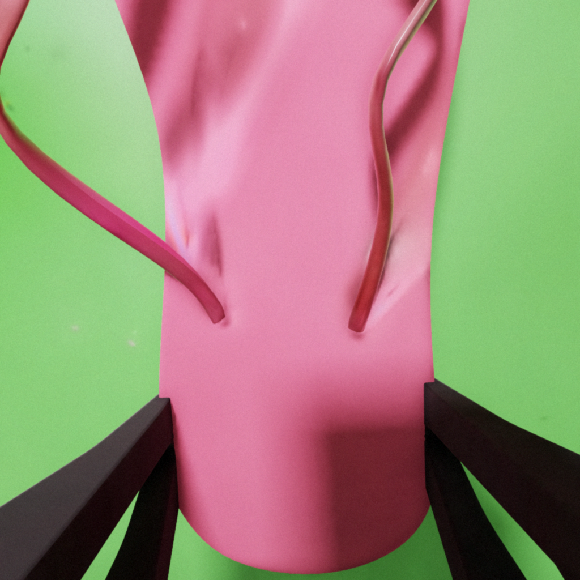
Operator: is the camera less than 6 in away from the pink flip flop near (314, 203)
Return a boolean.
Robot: True
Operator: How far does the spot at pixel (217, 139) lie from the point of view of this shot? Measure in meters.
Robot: 0.091 m
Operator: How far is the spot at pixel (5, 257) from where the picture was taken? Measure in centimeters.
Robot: 17.1 cm
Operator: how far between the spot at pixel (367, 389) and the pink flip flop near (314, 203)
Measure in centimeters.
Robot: 4.4 cm
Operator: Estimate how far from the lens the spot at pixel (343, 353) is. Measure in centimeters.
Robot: 9.9 cm
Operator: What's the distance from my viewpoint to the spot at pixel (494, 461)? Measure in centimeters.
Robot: 7.1 cm
